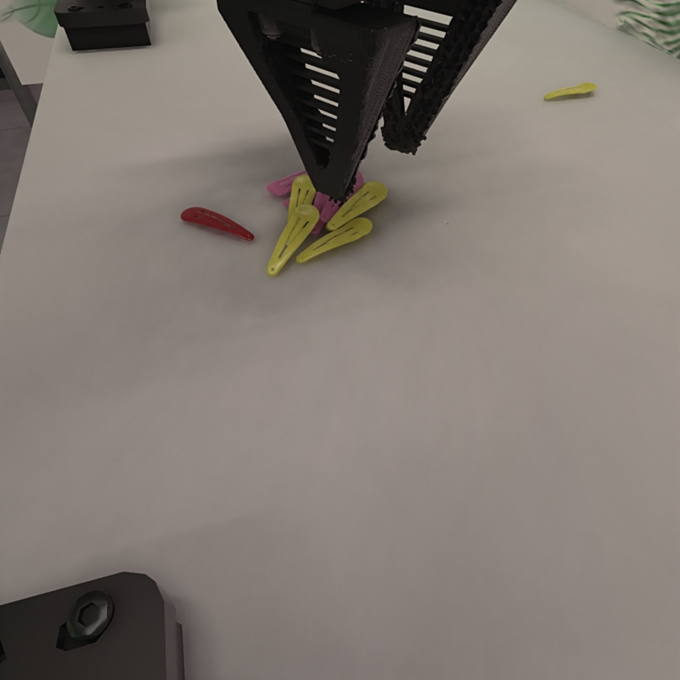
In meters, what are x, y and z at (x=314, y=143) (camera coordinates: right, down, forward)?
(-0.010, -0.078, 0.180)

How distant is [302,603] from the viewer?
0.13m

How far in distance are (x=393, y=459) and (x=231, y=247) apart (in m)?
0.13

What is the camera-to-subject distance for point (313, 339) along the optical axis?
7.42 inches

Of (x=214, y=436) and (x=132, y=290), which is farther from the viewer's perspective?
(x=132, y=290)

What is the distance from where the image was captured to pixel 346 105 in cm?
14.9

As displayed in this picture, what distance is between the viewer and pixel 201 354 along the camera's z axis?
18.2 centimetres

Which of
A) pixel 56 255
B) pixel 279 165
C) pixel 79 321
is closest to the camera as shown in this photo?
pixel 79 321

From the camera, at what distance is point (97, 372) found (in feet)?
0.58

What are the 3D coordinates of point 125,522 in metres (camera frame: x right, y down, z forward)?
(-0.067, 0.057, 0.141)

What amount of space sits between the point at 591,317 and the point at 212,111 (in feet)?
0.90

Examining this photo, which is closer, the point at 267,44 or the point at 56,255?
the point at 267,44

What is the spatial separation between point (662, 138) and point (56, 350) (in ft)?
1.24

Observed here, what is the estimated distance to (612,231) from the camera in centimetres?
23.9

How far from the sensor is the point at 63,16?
1.154 ft

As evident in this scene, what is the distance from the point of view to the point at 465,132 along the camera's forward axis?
0.997 ft

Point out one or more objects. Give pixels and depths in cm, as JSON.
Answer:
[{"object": "yellow hair clip", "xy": [360, 208], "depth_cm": 23.3}, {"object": "red hair clip", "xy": [210, 223], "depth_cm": 22.8}]

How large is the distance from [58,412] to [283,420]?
0.268 ft
